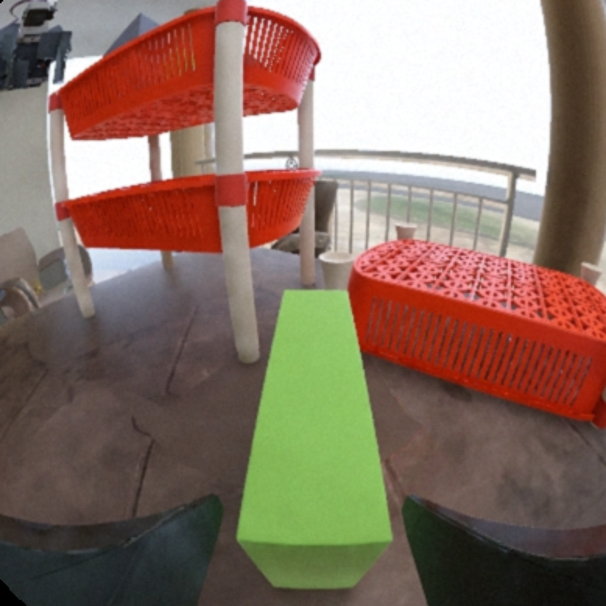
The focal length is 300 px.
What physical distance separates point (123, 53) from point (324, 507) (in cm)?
34.2

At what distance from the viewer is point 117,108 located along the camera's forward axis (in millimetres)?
204

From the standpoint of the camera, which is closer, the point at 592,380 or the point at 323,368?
the point at 323,368

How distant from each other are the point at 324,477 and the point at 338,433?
0.64 inches

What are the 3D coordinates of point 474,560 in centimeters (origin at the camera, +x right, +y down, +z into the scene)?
(3.7, 5.8, 4.0)

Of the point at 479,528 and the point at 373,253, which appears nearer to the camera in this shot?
the point at 479,528

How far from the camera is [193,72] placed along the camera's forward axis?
0.562 ft

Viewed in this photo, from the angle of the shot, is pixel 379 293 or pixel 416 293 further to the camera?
pixel 379 293

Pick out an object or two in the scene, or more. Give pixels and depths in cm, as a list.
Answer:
- green box (292, 469): 7.4 cm
- white leg (84, 295): 32.5 cm

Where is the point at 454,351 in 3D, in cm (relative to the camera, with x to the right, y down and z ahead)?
(12.1, 4.0, 21.5)

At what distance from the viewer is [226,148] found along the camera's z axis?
0.179 m

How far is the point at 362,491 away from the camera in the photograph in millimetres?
67

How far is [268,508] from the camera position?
0.206ft

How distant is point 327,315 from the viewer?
0.149 metres

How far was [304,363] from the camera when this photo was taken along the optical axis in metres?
0.116

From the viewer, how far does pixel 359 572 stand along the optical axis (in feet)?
0.236

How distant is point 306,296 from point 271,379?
0.069 metres

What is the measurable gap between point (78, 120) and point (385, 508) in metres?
0.410
